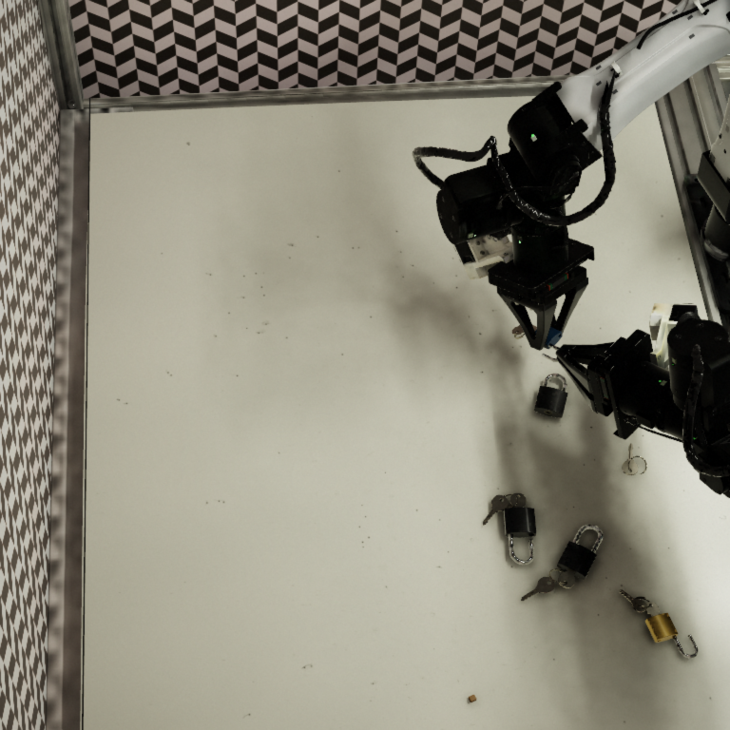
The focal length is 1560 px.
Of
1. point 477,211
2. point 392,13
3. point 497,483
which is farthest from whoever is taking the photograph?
point 392,13

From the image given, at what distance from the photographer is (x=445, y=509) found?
162.6 cm

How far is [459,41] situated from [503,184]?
19.18 inches

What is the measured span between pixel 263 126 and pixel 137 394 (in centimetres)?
40.6

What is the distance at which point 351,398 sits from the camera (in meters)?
1.695

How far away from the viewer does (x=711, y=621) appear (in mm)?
1568

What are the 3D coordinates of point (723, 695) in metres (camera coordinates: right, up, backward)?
(0.350, -0.322, -1.525)

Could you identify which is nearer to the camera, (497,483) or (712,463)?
(712,463)

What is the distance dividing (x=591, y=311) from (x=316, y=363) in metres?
0.319

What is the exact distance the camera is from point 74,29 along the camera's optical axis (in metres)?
1.882

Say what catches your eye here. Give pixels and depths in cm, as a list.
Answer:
- keys [564,578]: 157.8 cm
- gold padlock [662,624]: 155.1 cm
- black padlock [521,523]: 160.4 cm

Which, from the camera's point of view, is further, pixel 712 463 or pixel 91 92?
pixel 91 92

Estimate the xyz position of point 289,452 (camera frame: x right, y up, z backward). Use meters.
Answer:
(-0.080, -0.093, -1.656)

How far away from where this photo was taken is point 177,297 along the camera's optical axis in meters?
1.760

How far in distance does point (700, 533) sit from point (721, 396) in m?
0.232

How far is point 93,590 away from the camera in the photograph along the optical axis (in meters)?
1.562

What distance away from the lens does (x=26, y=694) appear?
1.406 m

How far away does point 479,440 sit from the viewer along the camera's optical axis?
5.487 feet
